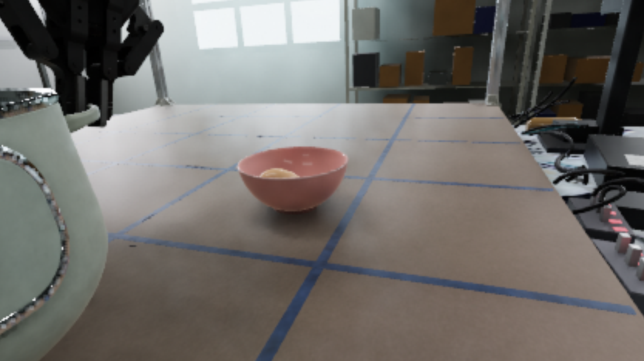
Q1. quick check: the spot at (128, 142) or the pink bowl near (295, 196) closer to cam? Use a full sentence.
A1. Looking at the spot at (128, 142) and the pink bowl near (295, 196), the camera sits closer to the pink bowl near (295, 196).

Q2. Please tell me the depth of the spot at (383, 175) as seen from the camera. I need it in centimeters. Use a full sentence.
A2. Measured from the camera, the spot at (383, 175) is 57 cm away.

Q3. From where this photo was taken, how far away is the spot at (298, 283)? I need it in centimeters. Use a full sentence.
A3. The spot at (298, 283) appears at a camera distance of 32 cm.

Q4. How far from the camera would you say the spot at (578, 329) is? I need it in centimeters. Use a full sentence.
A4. The spot at (578, 329) appears at a camera distance of 26 cm.

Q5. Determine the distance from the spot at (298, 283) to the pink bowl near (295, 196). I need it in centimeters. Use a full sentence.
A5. The spot at (298, 283) and the pink bowl near (295, 196) sit about 11 cm from each other.

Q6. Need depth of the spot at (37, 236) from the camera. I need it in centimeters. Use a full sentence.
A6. The distance between the lens and the spot at (37, 236) is 16 cm.

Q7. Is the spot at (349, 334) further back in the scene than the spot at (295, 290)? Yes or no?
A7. No

